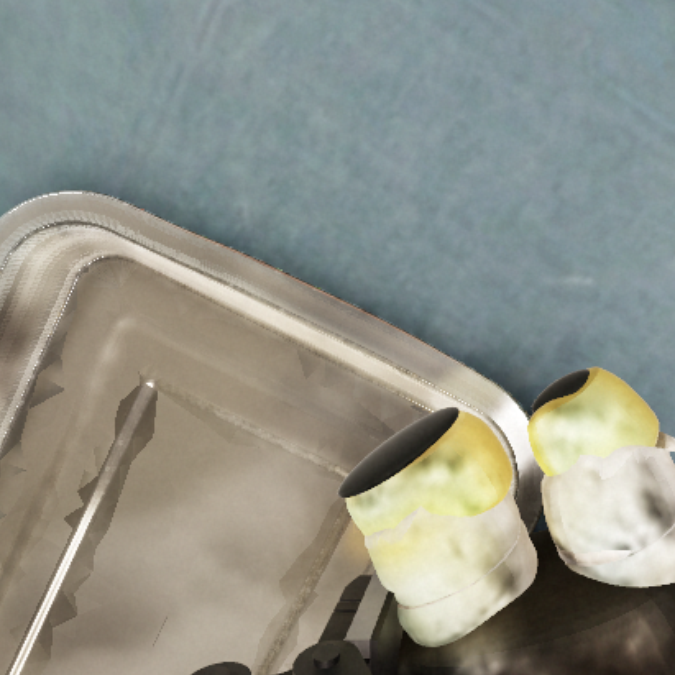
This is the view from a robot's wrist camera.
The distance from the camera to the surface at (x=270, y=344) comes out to 9.4 inches.
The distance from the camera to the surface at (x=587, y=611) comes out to 5.4 inches.
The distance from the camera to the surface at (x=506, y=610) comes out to 5.8 inches.
